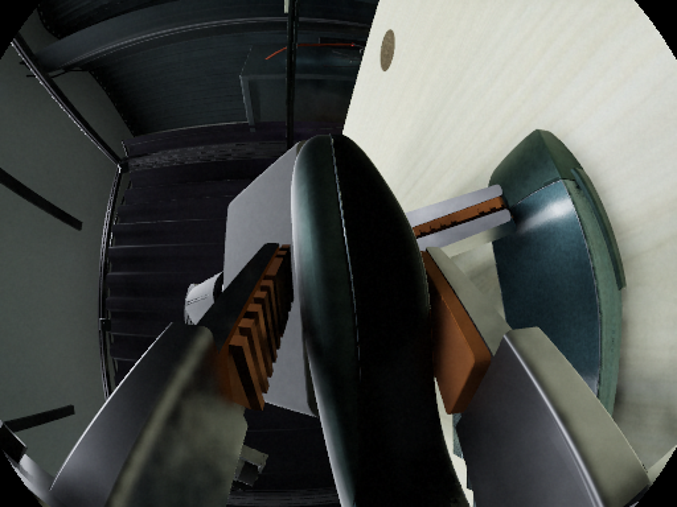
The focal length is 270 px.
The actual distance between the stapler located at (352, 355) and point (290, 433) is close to 1.86 meters.
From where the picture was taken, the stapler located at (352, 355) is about 0.04 meters away.
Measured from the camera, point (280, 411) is 1.46 meters away.
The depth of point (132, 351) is 1.32 meters.
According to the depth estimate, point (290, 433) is 1.46 meters from the camera.
